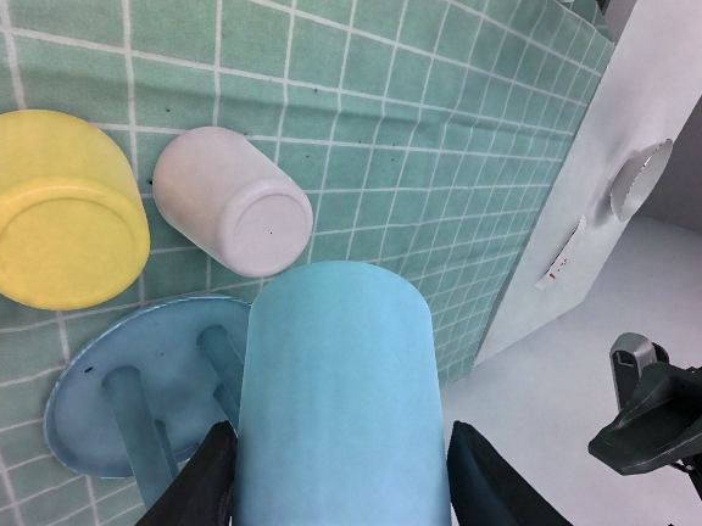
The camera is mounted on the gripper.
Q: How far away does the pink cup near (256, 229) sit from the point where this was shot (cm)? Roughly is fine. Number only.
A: 18
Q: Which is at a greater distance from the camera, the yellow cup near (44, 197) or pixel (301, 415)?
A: yellow cup near (44, 197)
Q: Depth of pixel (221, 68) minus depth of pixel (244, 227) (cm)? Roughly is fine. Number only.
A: 4
